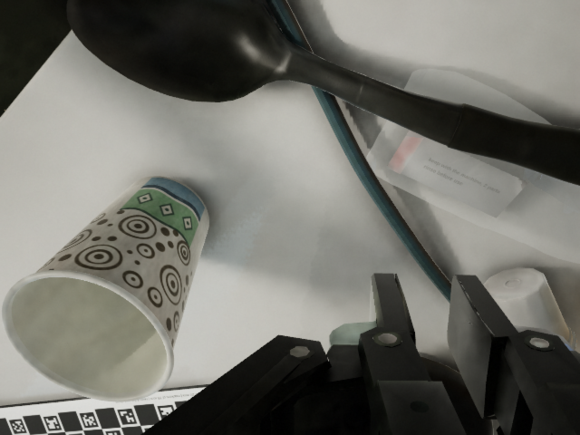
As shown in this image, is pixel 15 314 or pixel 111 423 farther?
pixel 111 423

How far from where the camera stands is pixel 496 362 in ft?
0.430

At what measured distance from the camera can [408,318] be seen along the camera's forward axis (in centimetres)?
13.7

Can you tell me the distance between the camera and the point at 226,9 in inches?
11.59

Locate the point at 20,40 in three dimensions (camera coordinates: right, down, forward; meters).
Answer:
(-0.589, -0.387, 1.283)

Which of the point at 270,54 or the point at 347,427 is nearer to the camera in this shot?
the point at 347,427

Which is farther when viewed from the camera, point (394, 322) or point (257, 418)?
point (394, 322)

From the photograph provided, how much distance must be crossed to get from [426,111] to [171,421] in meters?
0.216

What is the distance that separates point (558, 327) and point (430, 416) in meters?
0.279

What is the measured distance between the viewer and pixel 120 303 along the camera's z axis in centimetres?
36.0

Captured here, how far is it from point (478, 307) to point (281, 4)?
191 mm

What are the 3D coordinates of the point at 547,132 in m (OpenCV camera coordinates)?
(0.123, -0.040, 0.280)

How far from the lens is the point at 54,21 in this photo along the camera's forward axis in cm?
124.4

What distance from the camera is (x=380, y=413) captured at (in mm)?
96

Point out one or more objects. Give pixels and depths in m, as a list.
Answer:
- blue cable [375,187]: 0.325 m
- black spoon [238,53]: 0.305 m
- paper cup [98,307]: 0.350 m

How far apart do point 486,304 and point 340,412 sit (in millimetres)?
51

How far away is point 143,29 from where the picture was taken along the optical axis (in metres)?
0.298

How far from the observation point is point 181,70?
0.305m
